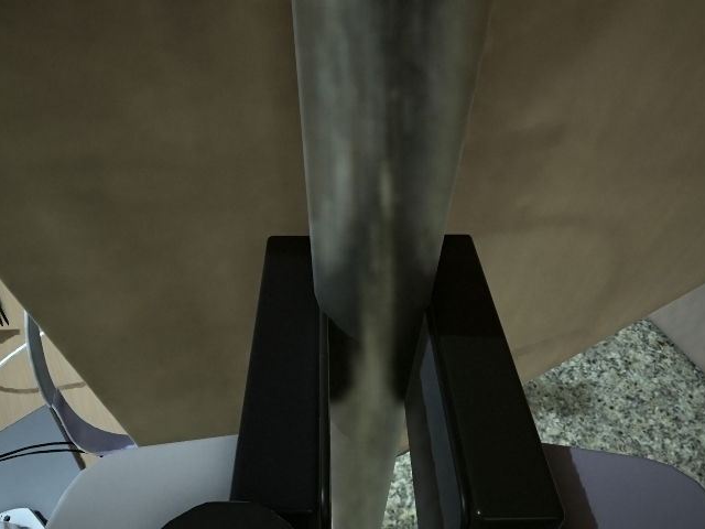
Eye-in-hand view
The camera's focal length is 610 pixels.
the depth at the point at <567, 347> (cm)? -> 25.2 cm
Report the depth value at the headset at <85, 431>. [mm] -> 660 mm
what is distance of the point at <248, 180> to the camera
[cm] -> 8.5 cm
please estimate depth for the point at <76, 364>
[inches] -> 3.8 in
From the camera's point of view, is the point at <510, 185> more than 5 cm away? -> yes
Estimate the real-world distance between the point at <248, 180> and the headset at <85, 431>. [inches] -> 26.3 in
